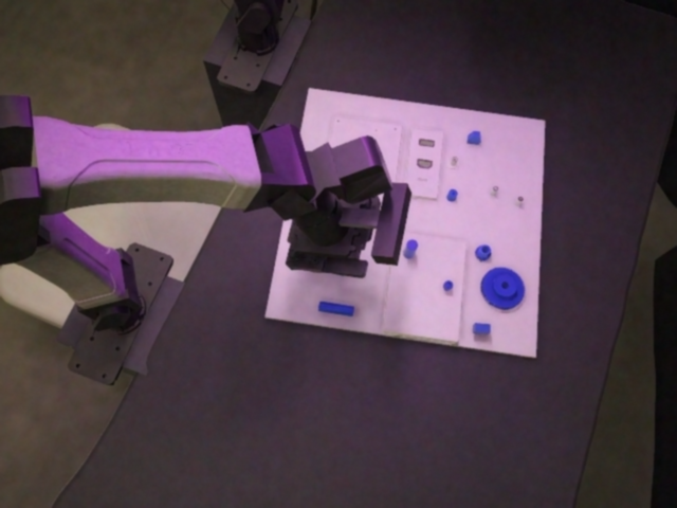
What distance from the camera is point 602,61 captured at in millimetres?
1015

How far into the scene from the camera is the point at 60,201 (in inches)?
18.74

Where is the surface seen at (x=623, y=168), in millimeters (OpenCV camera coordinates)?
(446, -133, 944)

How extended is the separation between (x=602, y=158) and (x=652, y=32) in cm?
27.0

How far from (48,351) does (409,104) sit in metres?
1.173

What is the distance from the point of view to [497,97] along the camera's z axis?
0.987 m

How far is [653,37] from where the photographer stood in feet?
3.381

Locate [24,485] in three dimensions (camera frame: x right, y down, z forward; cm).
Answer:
(-76.4, 56.3, 147.0)

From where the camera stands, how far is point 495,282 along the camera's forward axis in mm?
855

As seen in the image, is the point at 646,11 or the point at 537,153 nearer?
the point at 537,153

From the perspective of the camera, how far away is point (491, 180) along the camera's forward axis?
93.0cm

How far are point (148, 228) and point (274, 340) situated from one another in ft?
2.406

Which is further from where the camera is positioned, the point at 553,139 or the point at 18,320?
the point at 18,320

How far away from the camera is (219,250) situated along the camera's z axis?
892 mm

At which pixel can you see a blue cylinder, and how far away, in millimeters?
(344, 311), 843 millimeters

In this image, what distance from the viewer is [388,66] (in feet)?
3.292

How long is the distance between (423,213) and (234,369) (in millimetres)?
359

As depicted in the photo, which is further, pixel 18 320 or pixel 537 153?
pixel 18 320
